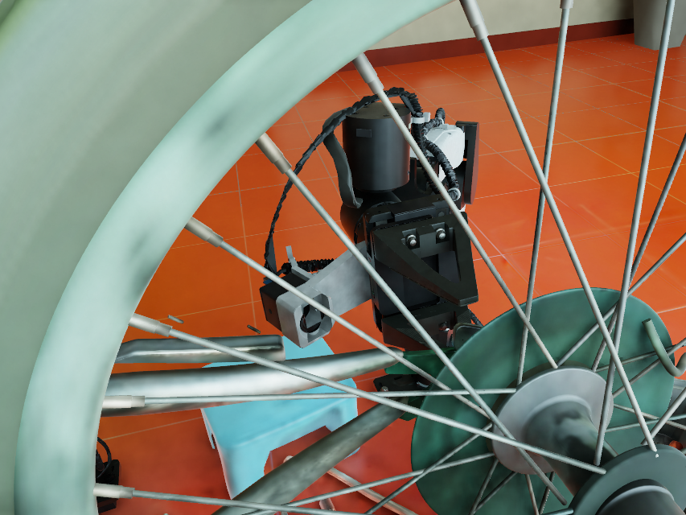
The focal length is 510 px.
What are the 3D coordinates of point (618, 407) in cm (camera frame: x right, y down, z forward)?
(13.6, 7.4, 24.7)

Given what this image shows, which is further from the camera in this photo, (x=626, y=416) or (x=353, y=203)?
(x=353, y=203)

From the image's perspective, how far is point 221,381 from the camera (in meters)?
0.23

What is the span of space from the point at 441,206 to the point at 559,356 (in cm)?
15.9

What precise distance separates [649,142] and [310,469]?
0.22m

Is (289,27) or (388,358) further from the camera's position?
(388,358)

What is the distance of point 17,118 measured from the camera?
108 millimetres

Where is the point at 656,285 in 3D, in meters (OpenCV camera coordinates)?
(0.706, 0.062, 1.119)

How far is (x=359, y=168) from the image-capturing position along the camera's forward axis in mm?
416

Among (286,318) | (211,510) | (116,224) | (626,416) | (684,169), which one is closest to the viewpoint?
(116,224)

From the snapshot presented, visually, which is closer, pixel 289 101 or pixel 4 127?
pixel 4 127

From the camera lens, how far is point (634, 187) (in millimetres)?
1527

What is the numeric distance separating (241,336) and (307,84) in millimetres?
133

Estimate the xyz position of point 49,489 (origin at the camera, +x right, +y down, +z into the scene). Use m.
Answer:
(-0.088, 0.070, 0.159)

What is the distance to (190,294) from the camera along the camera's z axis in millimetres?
1220

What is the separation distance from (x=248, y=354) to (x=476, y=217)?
1.35 m

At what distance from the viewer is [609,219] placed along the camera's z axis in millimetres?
1376

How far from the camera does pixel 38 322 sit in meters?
0.13

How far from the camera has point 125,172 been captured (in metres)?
0.12

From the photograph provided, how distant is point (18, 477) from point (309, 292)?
20.8cm

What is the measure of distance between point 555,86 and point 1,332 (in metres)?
0.17

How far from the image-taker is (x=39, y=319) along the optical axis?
13.4 cm

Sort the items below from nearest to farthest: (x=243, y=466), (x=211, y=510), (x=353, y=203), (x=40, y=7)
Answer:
(x=40, y=7) < (x=353, y=203) < (x=243, y=466) < (x=211, y=510)
